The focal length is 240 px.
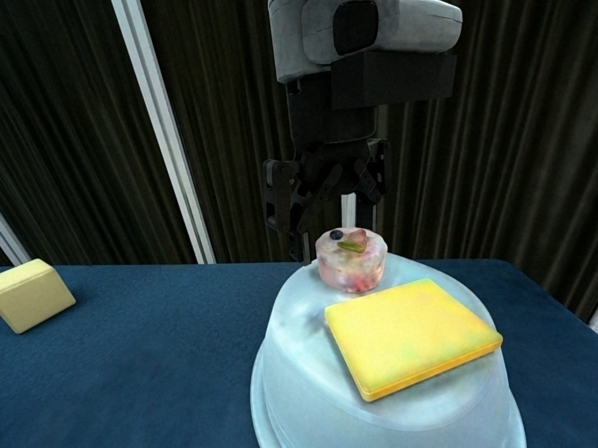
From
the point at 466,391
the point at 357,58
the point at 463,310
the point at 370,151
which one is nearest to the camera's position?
the point at 357,58

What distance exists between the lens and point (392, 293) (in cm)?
20.8

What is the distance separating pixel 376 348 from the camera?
164 millimetres

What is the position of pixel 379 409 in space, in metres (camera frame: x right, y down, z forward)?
(0.047, 0.109, 0.144)

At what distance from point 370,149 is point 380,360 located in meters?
0.19

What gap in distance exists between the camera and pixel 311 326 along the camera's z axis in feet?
0.66

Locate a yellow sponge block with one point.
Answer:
[409, 325]

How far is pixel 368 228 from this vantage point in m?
0.28

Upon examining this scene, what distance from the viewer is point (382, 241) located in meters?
0.23

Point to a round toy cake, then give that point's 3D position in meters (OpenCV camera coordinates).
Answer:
[355, 252], at (0.051, 0.026, 0.223)

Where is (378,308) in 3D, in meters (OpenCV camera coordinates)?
(0.063, 0.067, 0.195)

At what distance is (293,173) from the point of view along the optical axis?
0.672ft

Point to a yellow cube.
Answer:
[26,306]

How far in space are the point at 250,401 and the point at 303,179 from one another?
0.740 ft

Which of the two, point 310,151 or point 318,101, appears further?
point 310,151

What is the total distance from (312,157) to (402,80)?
0.08 metres

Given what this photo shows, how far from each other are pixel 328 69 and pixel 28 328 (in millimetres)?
528

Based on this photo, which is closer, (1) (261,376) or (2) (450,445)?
(2) (450,445)

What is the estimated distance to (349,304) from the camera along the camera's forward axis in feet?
0.66

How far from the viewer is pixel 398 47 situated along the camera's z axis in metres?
0.13
